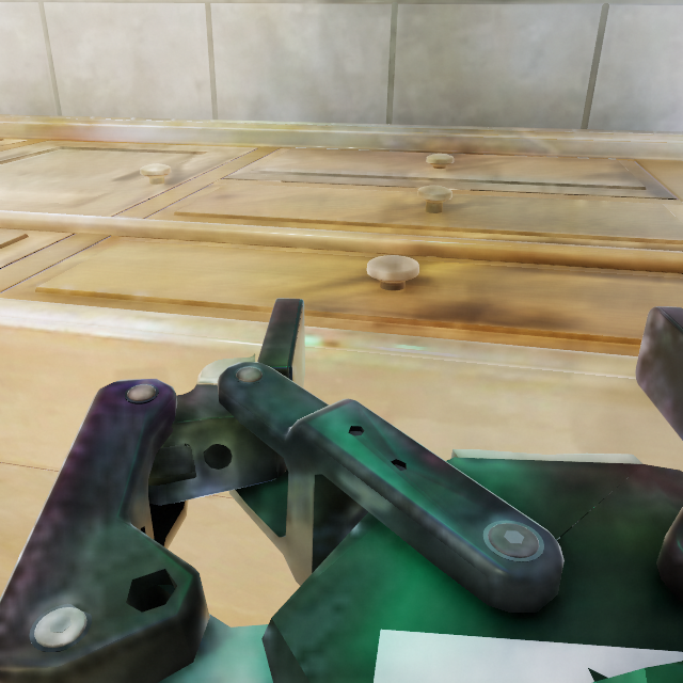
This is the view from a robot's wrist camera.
1. Out of the spot at (147, 347) and the spot at (667, 202), which one is the farther away?
spot at (667, 202)
2. What's farther from the viewpoint: the spot at (124, 596) or the spot at (384, 241)?
spot at (384, 241)
3. Could you estimate how far the spot at (342, 387) is from the camera, in cm? Leave out the unit.
25.4
